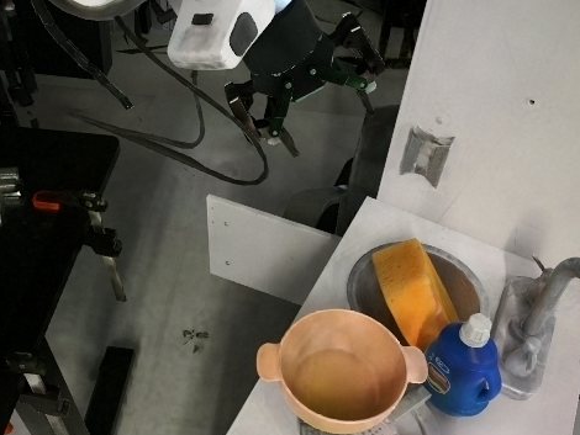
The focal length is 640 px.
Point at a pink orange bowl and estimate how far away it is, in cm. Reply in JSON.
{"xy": [310, 362], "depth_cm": 62.9}
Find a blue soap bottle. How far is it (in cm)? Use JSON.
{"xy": [448, 367], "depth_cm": 59.5}
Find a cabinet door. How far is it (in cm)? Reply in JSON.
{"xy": [285, 247], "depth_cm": 96.2}
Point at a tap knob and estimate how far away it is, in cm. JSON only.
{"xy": [527, 351], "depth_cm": 63.5}
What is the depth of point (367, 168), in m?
1.156
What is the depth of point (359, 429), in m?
0.555
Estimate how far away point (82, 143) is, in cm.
104.6
